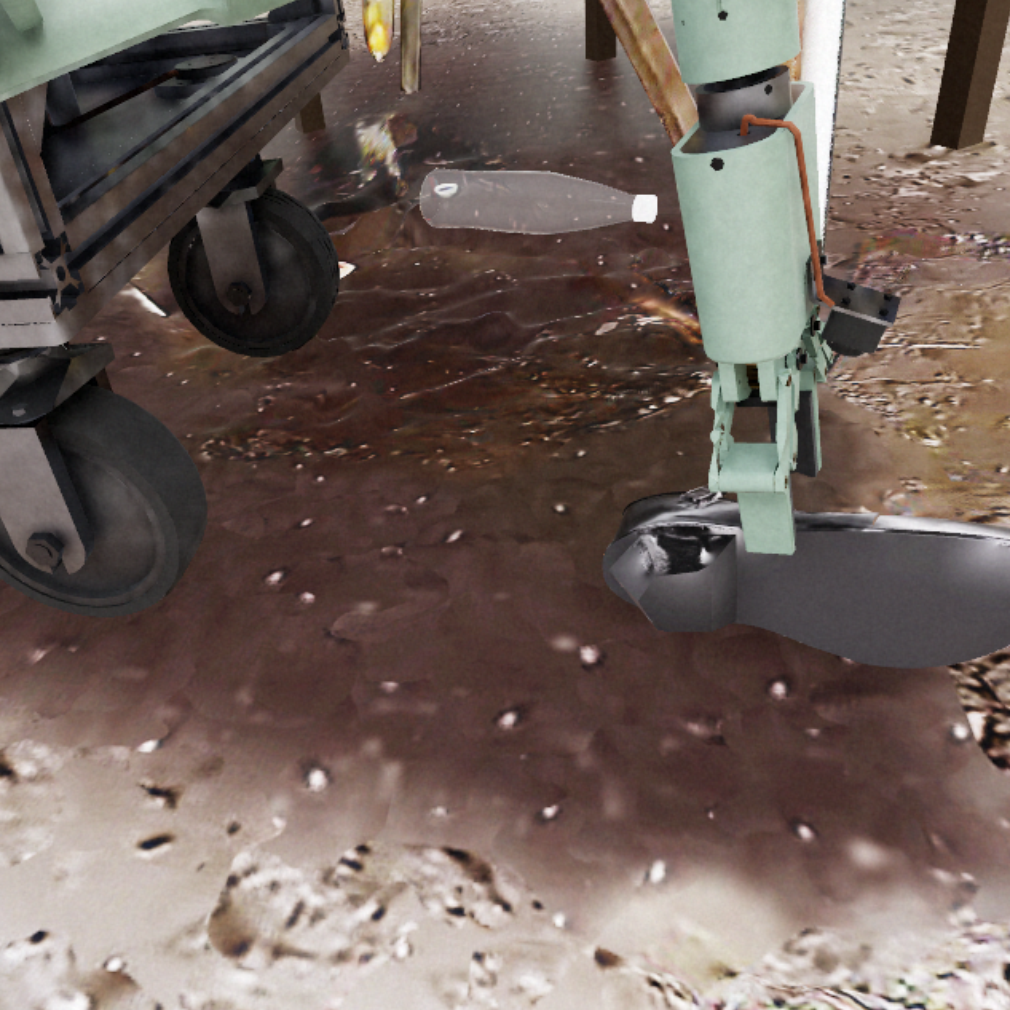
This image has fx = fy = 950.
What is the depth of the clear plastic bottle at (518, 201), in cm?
107.9
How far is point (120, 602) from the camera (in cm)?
58.3
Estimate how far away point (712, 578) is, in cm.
50.6
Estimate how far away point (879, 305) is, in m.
0.421
